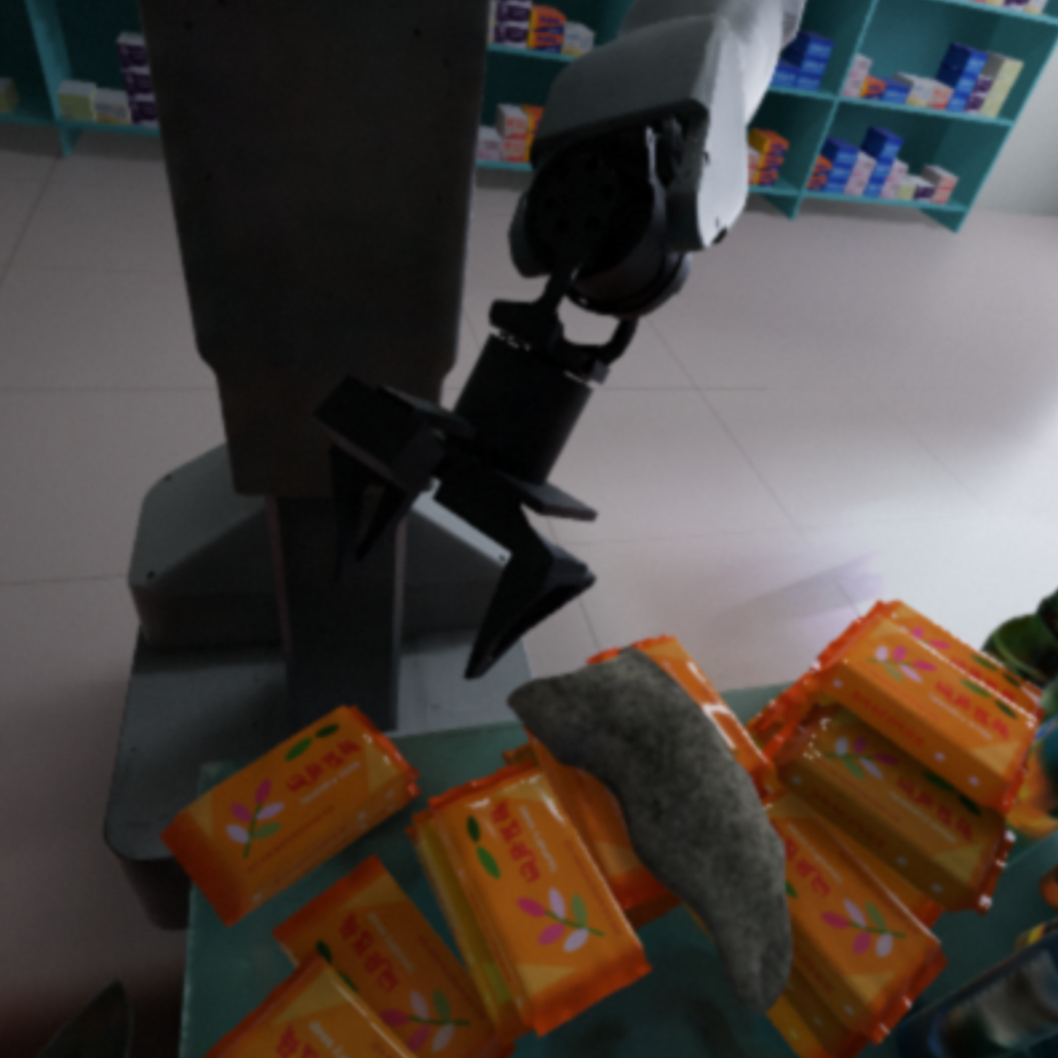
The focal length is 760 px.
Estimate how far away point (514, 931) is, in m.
0.36
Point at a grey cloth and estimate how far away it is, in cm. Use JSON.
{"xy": [677, 778], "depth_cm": 40.7}
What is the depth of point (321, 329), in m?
0.53
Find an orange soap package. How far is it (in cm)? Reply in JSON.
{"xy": [300, 810], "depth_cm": 41.9}
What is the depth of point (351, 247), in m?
0.50
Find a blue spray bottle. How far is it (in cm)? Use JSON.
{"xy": [941, 1032], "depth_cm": 40.1}
